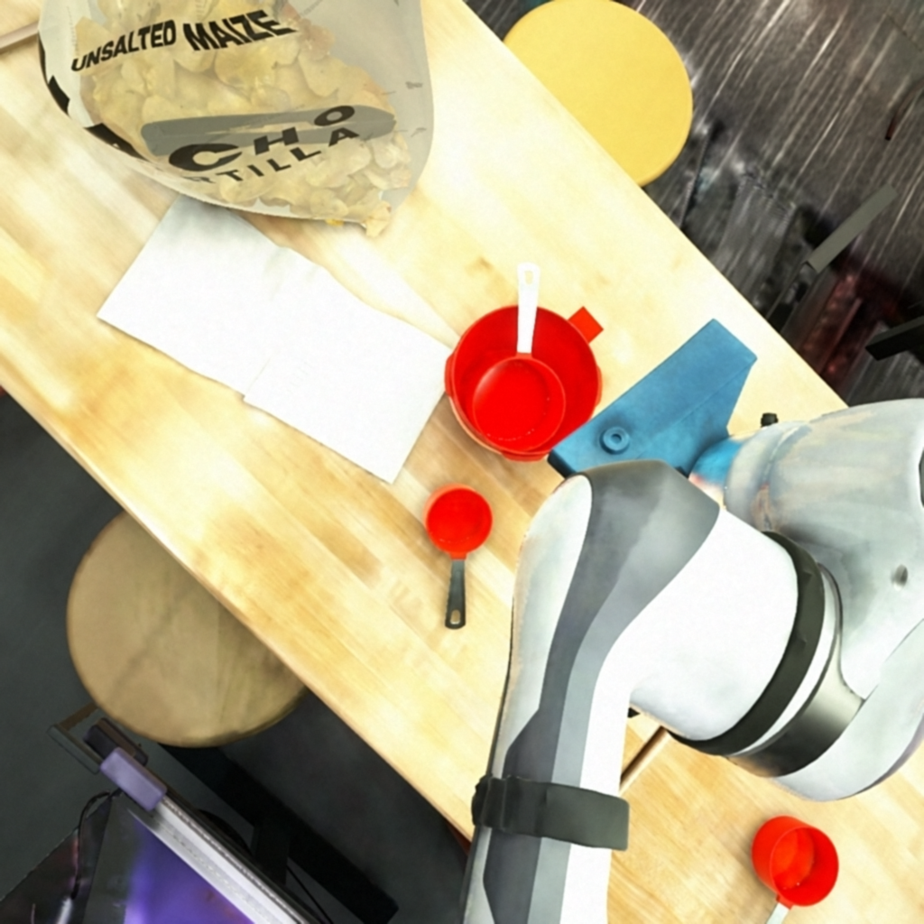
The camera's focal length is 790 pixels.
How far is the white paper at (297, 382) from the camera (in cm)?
75.6
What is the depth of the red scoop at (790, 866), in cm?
74.2
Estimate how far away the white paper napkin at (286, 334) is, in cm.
73.5
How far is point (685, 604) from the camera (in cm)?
29.8
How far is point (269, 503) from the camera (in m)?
0.736
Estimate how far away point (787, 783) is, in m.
0.332
